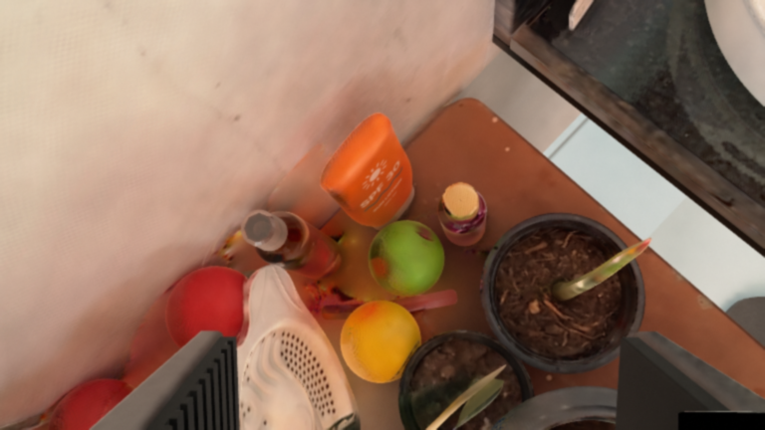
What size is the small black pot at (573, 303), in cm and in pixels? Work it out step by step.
True size ≈ 12.9 cm
Opposite edges: (481, 281), (645, 304)
Size in the image = sqrt((645 - 481)^2 + (304 - 281)^2) = 166 px
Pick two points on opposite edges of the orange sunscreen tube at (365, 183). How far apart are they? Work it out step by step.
True size ≈ 6.8 cm
Opposite edges: (342, 207), (402, 147)
Size in the image = sqrt((402 - 342)^2 + (207 - 147)^2) = 85 px
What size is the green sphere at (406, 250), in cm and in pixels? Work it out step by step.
True size ≈ 6.8 cm
Opposite edges: (406, 220), (406, 296)
Size in the image = 296 - 220 = 76 px
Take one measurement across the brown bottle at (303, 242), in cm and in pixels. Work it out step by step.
True size ≈ 4.1 cm
Opposite edges: (289, 270), (312, 226)
Size in the image = sqrt((312 - 289)^2 + (270 - 226)^2) = 50 px
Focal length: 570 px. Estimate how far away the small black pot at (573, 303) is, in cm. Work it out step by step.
Distance = focal length * true size / size in the image = 570 * 12.9 / 166 = 44.3 cm
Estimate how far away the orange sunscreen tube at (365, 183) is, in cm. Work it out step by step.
Distance = focal length * true size / size in the image = 570 * 6.8 / 85 = 45.6 cm
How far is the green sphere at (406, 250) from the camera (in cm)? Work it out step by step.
Distance = focal length * true size / size in the image = 570 * 6.8 / 76 = 51.0 cm
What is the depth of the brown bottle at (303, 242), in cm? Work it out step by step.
Distance = focal length * true size / size in the image = 570 * 4.1 / 50 = 46.7 cm
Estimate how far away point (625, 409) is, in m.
0.107
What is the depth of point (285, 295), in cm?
45.5
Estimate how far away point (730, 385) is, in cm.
8.6
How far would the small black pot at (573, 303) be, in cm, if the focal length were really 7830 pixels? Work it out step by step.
Distance = focal length * true size / size in the image = 7830 * 12.9 / 166 = 608.5 cm
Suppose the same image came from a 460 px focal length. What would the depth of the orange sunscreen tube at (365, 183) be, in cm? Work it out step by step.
Distance = focal length * true size / size in the image = 460 * 6.8 / 85 = 36.8 cm
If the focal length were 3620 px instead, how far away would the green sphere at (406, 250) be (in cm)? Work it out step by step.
Distance = focal length * true size / size in the image = 3620 * 6.8 / 76 = 323.9 cm
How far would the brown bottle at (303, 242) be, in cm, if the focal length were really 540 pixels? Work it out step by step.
Distance = focal length * true size / size in the image = 540 * 4.1 / 50 = 44.3 cm
